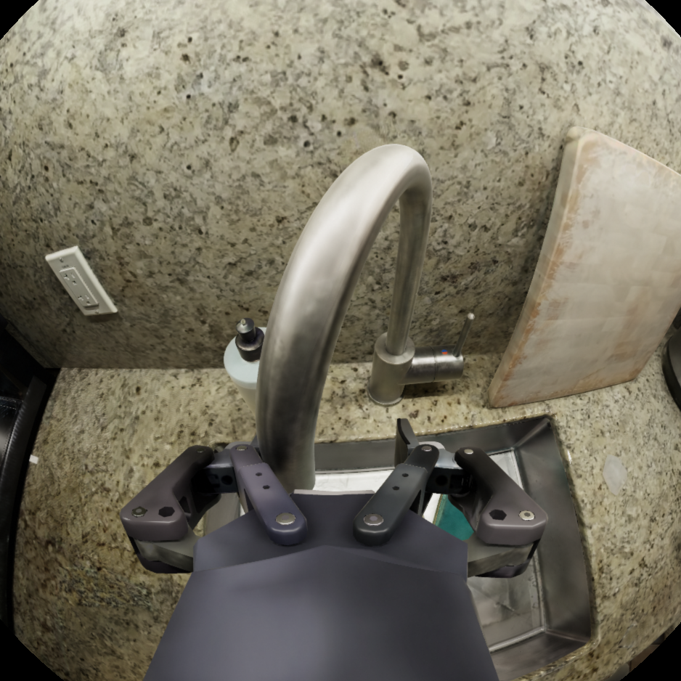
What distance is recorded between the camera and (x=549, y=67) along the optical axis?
14.0cm

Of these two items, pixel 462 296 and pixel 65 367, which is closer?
pixel 462 296

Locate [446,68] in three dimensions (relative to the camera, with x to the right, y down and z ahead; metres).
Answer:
(0.080, -0.205, 0.160)

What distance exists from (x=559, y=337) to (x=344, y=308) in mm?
353

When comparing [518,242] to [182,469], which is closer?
[182,469]

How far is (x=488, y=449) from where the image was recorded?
19.76 inches

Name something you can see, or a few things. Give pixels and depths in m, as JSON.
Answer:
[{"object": "stove", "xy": [11, 419], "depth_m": 0.330}, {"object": "cutting board", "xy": [574, 329], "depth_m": 0.311}, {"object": "faucet spout", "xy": [305, 344], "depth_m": 0.091}]

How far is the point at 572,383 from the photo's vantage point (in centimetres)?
39.0

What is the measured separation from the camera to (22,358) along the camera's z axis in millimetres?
358

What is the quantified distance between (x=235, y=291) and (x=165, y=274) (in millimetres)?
87

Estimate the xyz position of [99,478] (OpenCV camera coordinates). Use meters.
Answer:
(-0.371, 0.217, 0.341)

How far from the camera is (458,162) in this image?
22.6 cm

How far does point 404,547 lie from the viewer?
2.91 inches

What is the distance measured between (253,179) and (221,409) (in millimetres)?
322

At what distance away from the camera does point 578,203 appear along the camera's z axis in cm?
20.6

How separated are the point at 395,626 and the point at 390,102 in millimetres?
275

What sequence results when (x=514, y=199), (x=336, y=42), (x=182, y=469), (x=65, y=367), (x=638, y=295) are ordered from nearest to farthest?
(x=182, y=469)
(x=336, y=42)
(x=514, y=199)
(x=638, y=295)
(x=65, y=367)

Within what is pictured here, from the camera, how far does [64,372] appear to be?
0.46 metres
